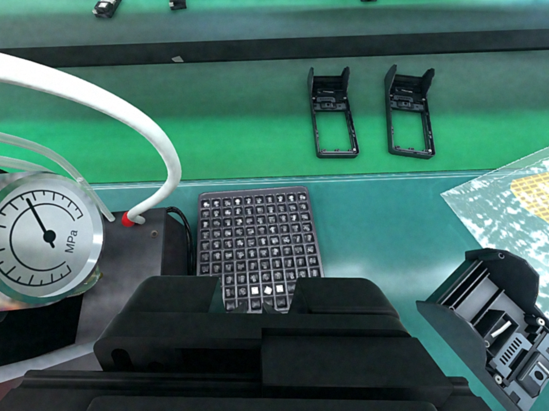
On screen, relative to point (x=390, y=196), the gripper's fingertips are lower.
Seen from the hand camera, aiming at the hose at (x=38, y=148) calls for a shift up.
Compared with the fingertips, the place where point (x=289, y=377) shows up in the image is lower.
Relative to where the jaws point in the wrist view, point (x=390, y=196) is 0.023 m up.
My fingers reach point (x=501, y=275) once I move 0.194 m right, 0.018 m up and 0.016 m forward.
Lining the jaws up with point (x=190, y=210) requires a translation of 0.097 m left and 0.005 m up.
